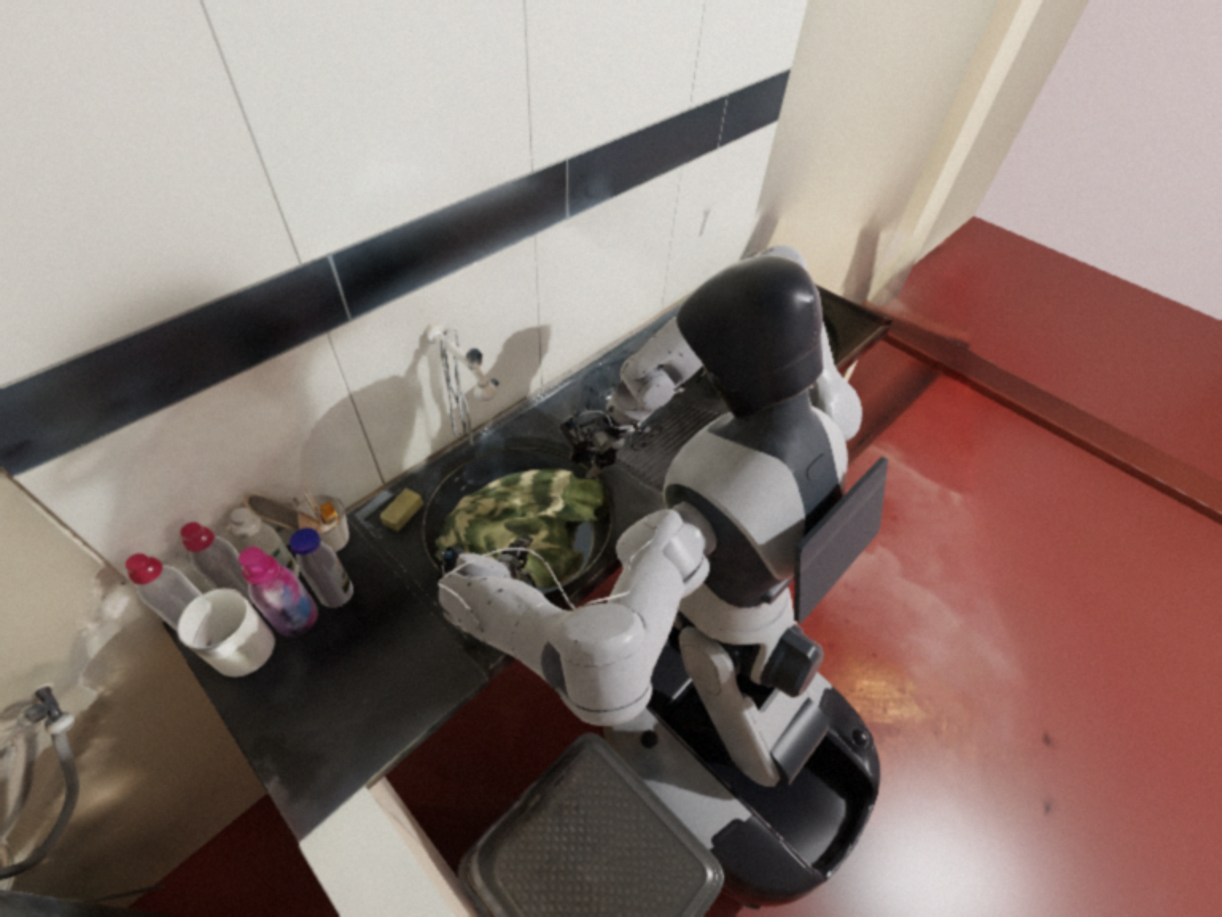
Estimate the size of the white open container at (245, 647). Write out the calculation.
True size ~ 16.9 cm
Edge pixels: (194, 600), (260, 666)
Apparent size = sqrt((260 - 194)**2 + (666 - 600)**2) = 93 px
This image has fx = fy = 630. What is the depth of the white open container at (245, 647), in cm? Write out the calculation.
Distance from the camera = focal length * true size / apparent size = 630 * 16.9 / 93 = 114.5 cm
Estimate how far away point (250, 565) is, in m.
1.031
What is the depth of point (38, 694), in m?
1.091
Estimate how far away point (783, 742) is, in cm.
147.9
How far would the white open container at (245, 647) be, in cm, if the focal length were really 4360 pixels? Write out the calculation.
Distance from the camera = focal length * true size / apparent size = 4360 * 16.9 / 93 = 792.3 cm
